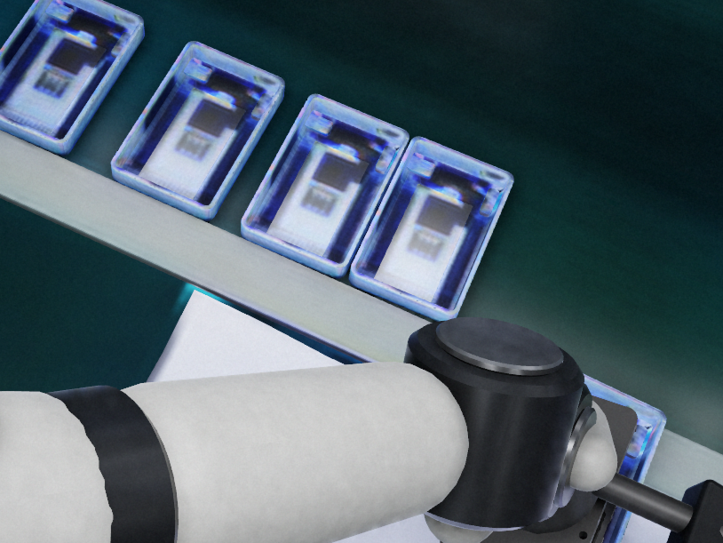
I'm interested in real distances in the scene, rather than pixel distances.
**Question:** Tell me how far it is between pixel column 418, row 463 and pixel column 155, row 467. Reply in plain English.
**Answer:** distance from pixel column 418, row 463 to pixel column 155, row 467 is roughly 9.9 cm

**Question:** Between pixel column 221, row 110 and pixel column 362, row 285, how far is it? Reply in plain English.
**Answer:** Pixel column 221, row 110 lies at a distance from pixel column 362, row 285 of about 15.8 cm.

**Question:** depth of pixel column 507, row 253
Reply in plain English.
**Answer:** By my estimate, pixel column 507, row 253 is 83.9 cm from the camera.

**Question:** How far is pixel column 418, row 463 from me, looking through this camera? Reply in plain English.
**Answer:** Seen from the camera, pixel column 418, row 463 lies at a depth of 41.4 cm.

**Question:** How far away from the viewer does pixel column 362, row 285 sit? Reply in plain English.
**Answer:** The distance from the camera to pixel column 362, row 285 is 80.6 cm.

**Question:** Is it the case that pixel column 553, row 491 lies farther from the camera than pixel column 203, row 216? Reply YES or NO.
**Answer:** NO

